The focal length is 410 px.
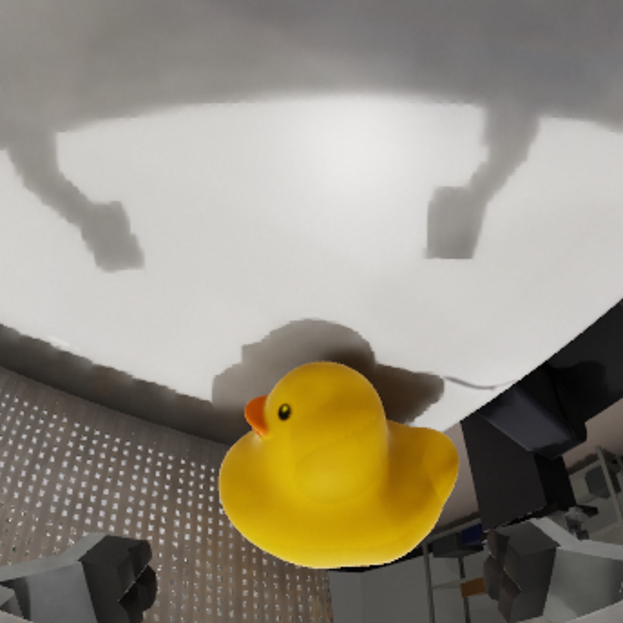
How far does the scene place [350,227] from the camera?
0.107 metres

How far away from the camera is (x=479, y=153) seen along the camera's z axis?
9.0 centimetres

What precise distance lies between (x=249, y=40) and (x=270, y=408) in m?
0.103

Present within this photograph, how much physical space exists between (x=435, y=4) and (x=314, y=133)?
0.041 meters

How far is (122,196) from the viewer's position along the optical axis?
97 millimetres

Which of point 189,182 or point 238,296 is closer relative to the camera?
point 189,182

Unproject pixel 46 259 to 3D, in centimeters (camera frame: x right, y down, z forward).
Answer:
(-8.4, -1.7, 11.0)

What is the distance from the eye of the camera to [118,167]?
0.091 meters

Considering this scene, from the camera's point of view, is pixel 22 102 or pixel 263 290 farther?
pixel 263 290

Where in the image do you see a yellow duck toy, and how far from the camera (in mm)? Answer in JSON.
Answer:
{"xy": [390, 491], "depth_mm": 125}

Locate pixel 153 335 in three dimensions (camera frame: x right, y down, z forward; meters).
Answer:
(-0.056, 0.008, 0.136)

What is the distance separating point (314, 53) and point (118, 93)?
0.148 ft

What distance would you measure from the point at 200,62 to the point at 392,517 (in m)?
0.140

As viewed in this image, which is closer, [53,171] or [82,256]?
[53,171]

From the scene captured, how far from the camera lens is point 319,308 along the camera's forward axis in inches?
5.02

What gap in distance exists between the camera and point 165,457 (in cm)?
17.0

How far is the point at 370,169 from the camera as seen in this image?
0.095 metres

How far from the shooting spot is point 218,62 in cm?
7.5
